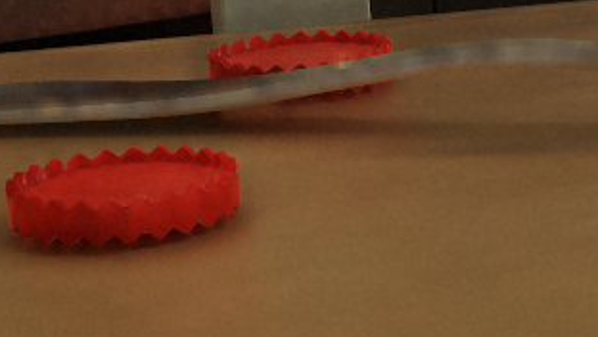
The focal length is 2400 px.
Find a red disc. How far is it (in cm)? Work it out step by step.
Location: (112, 192)
Opposite edges: (6, 203), (239, 188)
Size in pixels = √((239 - 6)² + (203 - 188)²) = 233 px
Actual size ≈ 3.1 cm
Depth = focal length × actual size / size in pixels = 2400 × 3.1 / 233 = 31.9 cm
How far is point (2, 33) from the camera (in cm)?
70.8
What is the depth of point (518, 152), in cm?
36.1
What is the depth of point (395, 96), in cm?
40.5
